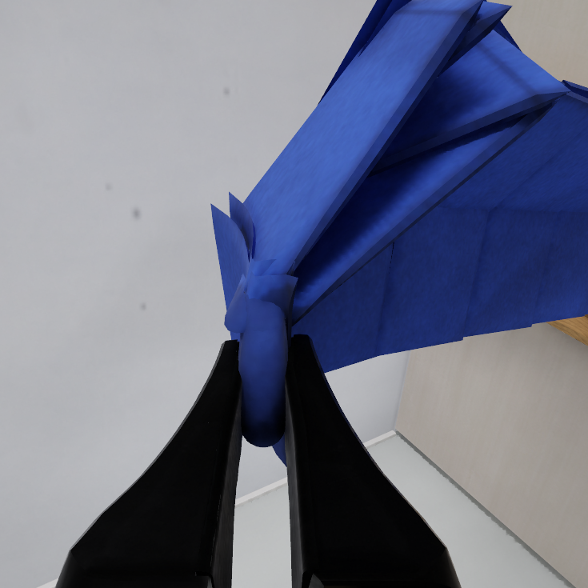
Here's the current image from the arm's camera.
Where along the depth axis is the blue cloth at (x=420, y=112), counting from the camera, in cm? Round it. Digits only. 15
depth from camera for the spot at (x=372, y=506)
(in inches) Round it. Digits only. 4
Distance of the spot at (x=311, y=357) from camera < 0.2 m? yes
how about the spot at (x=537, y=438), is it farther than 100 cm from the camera no
